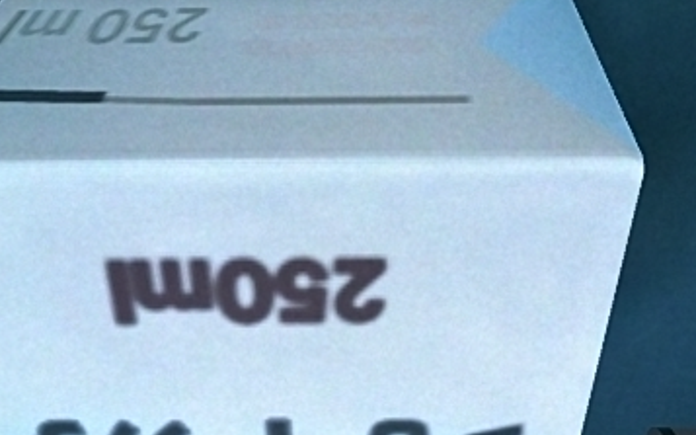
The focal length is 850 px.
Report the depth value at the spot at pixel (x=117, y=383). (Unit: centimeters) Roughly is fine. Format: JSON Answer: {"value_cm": 8}
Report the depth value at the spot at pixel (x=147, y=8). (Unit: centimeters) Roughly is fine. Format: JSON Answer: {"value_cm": 9}
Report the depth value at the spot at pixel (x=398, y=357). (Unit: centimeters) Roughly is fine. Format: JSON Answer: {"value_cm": 8}
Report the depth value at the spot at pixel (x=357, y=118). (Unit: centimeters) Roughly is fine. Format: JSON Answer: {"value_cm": 7}
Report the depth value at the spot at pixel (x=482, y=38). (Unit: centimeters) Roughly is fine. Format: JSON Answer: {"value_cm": 9}
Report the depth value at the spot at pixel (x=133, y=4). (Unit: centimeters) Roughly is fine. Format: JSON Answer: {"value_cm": 9}
